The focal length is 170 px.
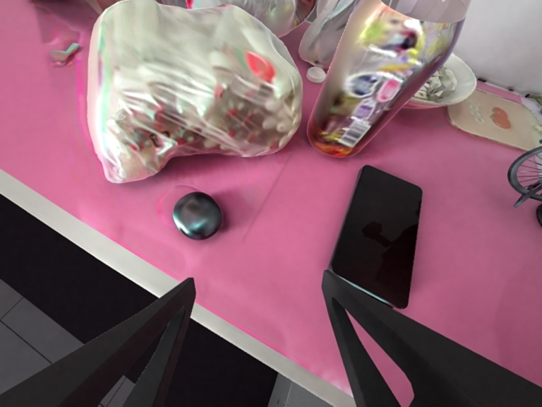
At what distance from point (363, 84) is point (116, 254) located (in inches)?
11.66

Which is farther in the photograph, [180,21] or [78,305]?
[78,305]

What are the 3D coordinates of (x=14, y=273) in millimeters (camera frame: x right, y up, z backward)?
(-1186, -325, -786)

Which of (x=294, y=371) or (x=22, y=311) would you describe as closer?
(x=294, y=371)

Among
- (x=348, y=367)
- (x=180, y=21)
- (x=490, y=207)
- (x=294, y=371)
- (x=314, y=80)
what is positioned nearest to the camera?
(x=348, y=367)

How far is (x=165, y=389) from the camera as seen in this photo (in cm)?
7.3

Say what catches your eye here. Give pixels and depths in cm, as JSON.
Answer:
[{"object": "small white lid", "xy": [315, 73], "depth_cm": 32.2}, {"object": "shiny dark rounded disc", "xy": [203, 222], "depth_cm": 17.9}, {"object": "tea bottle", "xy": [357, 105], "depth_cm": 17.1}, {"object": "black phone", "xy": [379, 248], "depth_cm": 18.4}]

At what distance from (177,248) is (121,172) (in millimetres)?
102

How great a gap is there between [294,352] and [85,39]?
0.617 metres

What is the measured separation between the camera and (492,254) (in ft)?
0.686

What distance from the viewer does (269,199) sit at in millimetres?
218

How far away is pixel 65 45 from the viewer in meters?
0.318

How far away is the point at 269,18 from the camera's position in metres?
0.289

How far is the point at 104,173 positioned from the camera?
8.41 inches

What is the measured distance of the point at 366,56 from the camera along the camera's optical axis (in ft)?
0.453

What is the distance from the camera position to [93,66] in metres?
0.185

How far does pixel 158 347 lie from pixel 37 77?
0.473 meters

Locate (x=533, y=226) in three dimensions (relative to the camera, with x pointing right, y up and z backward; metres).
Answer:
(0.355, -0.031, -0.230)
